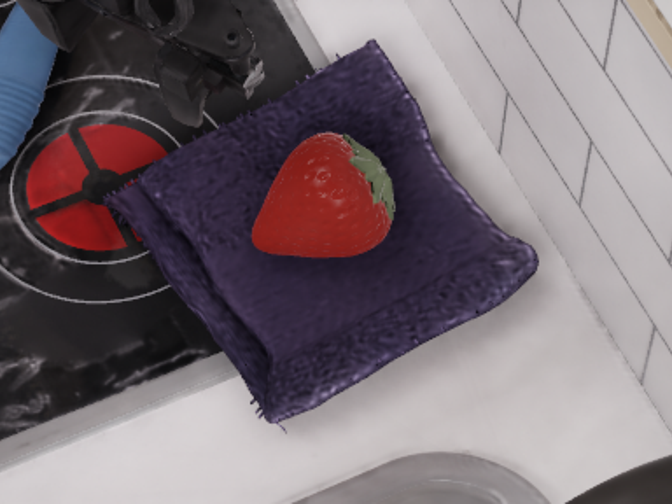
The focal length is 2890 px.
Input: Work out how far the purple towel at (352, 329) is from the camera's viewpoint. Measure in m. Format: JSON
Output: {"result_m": 0.925}
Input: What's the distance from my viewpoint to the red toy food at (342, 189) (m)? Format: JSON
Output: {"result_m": 0.912}
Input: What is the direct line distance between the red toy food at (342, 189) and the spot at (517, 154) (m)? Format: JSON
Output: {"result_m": 0.083}
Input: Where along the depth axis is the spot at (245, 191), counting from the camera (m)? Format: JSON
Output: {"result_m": 0.952}
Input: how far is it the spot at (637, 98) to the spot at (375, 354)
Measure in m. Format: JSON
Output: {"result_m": 0.130}
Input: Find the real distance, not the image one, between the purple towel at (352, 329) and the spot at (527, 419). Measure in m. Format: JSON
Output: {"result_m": 0.064}
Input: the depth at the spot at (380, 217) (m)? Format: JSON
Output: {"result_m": 0.921}
